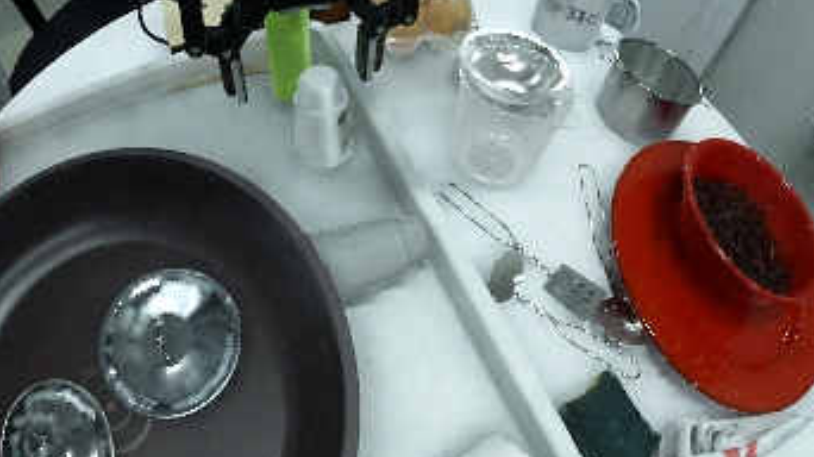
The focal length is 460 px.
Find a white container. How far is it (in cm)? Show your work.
Pixel: (317, 151)
Edges: (295, 130), (349, 127)
Size in the image = √((349 − 295)² + (130 − 127)²) = 54 px
Real size ≈ 3.9 cm
Distance from the camera = focal length × real size / size in the image = 460 × 3.9 / 54 = 33.2 cm
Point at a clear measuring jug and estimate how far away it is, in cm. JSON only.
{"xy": [496, 82], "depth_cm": 33.9}
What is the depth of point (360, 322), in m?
0.273
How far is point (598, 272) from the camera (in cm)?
31.1
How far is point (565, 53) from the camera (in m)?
0.462
